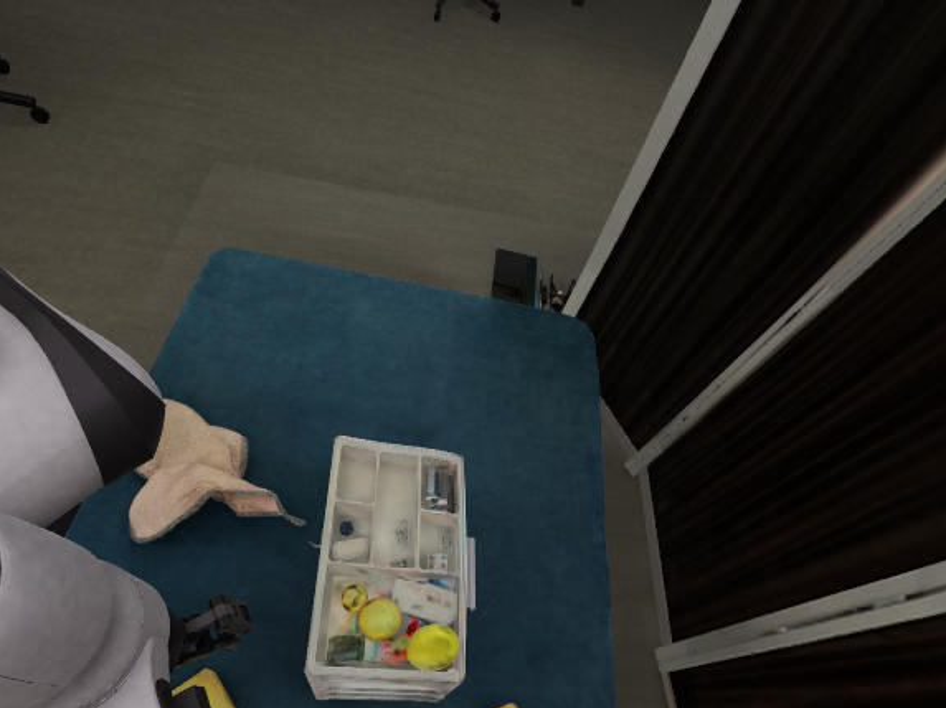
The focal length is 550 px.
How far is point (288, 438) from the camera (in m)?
0.79
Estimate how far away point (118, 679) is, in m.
0.31
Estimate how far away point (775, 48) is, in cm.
97.7
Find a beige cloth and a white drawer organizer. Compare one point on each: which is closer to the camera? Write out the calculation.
Beige cloth: pixel (182, 464), depth ≈ 69.6 cm
White drawer organizer: pixel (368, 482), depth ≈ 54.5 cm
Depths: 54.5 < 69.6
Answer: white drawer organizer
